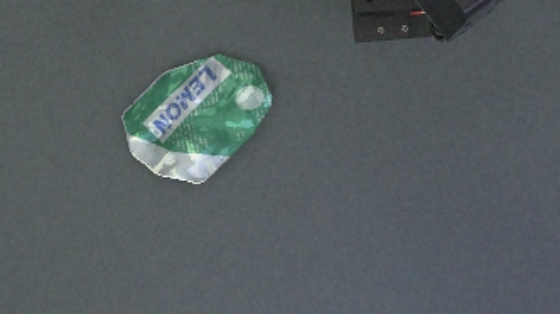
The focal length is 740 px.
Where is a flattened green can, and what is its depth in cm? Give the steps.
Location: (216, 97)
Edge pixels: (146, 165), (249, 62)
Size in pixels = √((249 - 146)² + (165 - 62)²) = 146 px
Actual size ≈ 14.0 cm
Depth = focal length · actual size / size in pixels = 740 · 14.0 / 146 = 71.0 cm
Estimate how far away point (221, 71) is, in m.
0.718
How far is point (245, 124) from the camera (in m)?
0.706
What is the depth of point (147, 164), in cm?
70.9
